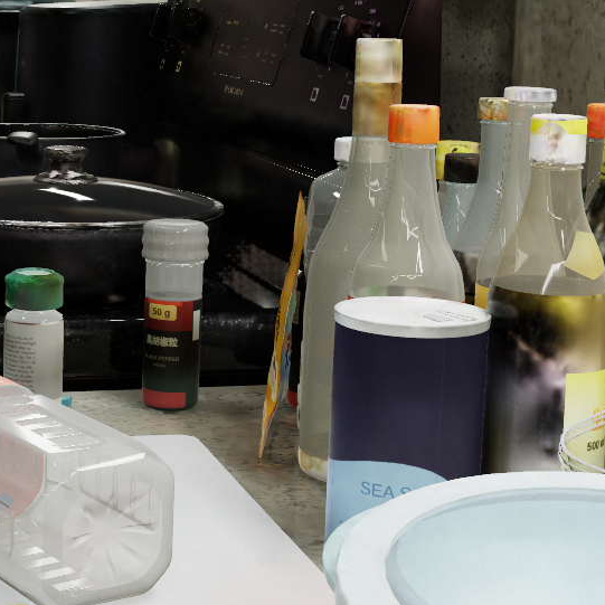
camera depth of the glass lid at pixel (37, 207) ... 128.0 cm
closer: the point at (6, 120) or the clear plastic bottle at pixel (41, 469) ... the clear plastic bottle at pixel (41, 469)
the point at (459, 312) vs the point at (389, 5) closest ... the point at (459, 312)
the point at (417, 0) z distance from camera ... 129.8 cm
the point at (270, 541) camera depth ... 92.5 cm
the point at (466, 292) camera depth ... 105.9 cm
